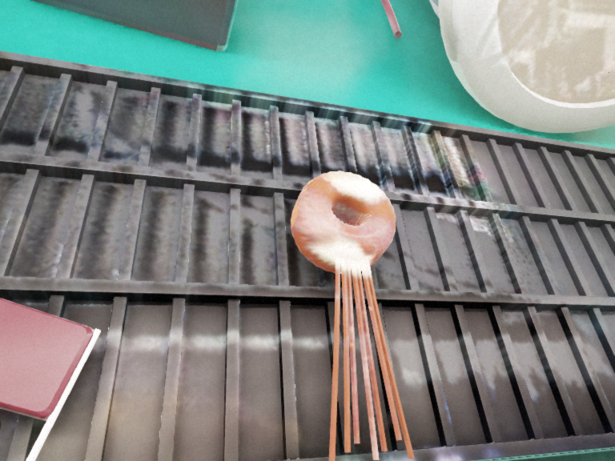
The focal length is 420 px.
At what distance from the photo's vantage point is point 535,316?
0.152 metres

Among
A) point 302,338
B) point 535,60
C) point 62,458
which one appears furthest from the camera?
point 535,60

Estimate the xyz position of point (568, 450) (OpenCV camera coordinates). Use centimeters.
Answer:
(7.7, 6.5, 12.4)

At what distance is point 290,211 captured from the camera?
15.2 centimetres

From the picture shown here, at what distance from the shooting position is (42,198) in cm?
12.9

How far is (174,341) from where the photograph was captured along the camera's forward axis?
0.113m

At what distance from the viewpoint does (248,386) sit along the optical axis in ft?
0.378

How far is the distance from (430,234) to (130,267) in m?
0.108

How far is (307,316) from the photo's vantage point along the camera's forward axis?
131mm

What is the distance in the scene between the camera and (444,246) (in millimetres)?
160

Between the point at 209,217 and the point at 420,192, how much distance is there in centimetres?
8.7

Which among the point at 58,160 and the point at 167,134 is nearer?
the point at 58,160

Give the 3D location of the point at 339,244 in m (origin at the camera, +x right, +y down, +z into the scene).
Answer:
(0.009, 0.004, 0.121)

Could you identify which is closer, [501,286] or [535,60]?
[501,286]

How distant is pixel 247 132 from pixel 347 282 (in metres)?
0.081

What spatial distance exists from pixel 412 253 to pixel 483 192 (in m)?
0.052

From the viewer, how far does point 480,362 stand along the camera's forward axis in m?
0.139
